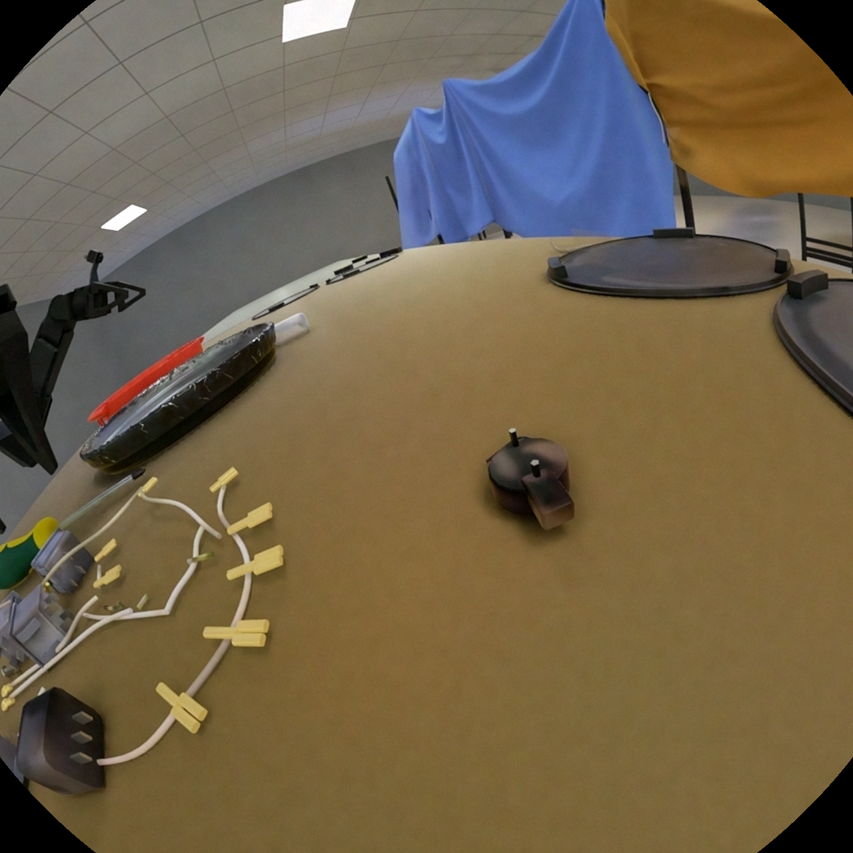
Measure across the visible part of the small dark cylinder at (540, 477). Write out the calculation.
Physical span ≈ 2.0 cm
Edge pixels: (490, 483), (570, 474)
Span in pixels = √((570 - 490)² + (483 - 474)²) = 81 px
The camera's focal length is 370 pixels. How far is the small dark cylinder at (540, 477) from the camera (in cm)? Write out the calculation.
Distance = focal length × physical span / span in pixels = 370 × 2.0 / 81 = 9.1 cm
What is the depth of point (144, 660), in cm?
7.7
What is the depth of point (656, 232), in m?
0.28
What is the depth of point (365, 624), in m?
0.08
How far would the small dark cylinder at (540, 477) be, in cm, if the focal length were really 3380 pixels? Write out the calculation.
Distance = focal length × physical span / span in pixels = 3380 × 2.0 / 81 = 83.5 cm
